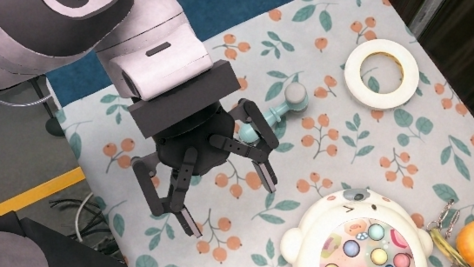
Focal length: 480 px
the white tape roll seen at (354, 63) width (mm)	128
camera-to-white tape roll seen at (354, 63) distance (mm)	824
